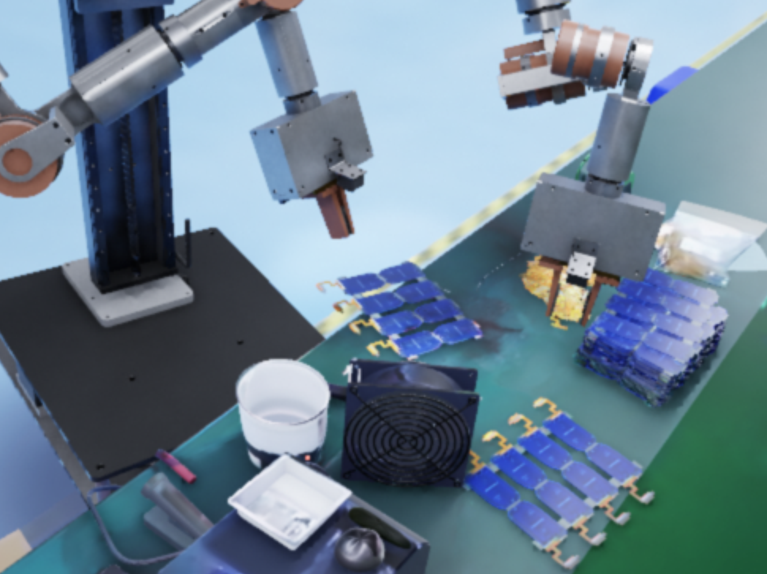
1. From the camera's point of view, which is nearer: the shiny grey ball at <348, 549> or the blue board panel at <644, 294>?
The shiny grey ball, it seems.
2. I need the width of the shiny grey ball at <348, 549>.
I'd put it at 38 mm.
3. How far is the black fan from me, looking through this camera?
Estimated at 833 mm.
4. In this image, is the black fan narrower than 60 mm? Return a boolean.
False
